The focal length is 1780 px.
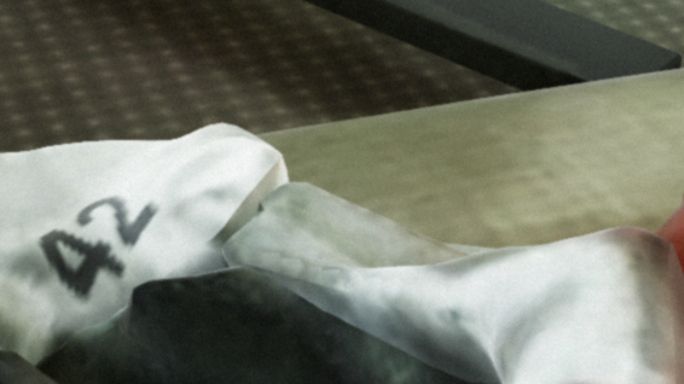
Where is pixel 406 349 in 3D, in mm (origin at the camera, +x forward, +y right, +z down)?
(239, 9, 21)

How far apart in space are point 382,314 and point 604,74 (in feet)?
3.245

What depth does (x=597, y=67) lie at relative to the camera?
1.214 meters

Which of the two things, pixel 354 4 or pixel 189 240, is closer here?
pixel 189 240

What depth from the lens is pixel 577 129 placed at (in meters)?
0.436

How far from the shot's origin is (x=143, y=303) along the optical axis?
250mm

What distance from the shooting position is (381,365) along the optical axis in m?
0.244

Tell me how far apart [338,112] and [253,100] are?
6.3cm

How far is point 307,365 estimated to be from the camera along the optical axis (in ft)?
0.831

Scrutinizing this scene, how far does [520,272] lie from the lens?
0.712ft

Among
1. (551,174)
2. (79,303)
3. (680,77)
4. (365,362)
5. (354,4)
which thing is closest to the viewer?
(365,362)

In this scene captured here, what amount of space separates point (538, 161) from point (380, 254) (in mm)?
158

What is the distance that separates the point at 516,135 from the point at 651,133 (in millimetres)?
34

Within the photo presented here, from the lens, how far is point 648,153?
1.403 feet

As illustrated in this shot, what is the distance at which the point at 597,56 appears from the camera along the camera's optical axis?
48.30 inches

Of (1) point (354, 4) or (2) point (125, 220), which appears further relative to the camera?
(1) point (354, 4)

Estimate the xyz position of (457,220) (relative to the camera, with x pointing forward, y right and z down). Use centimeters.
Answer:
(40.0, 2.6, 0.6)
